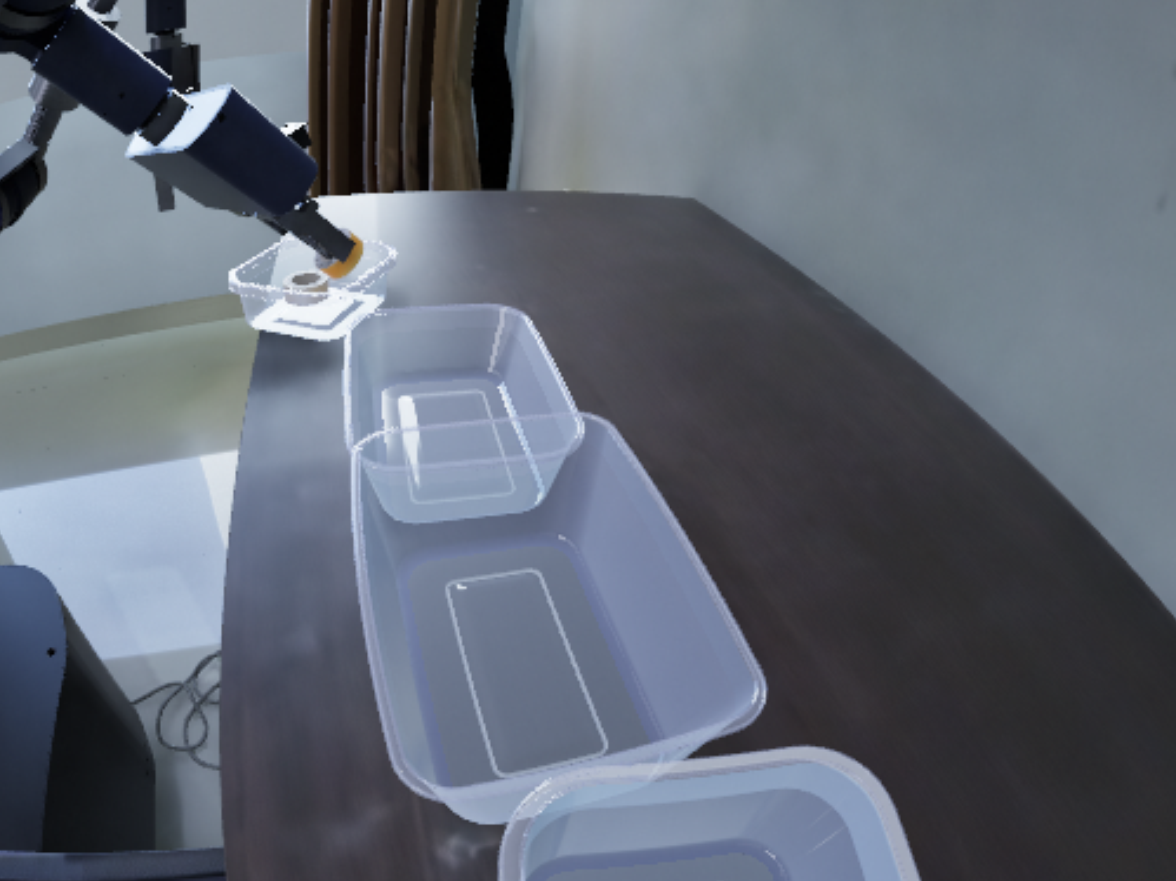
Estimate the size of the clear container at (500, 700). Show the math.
True span ≈ 16.1 cm
Edge pixels: (471, 419), (594, 765)
Span in pixels = √((594 − 471)² + (765 − 419)²) = 367 px
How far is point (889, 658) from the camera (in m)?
0.298
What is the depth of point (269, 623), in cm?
27.3
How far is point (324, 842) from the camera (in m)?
0.199
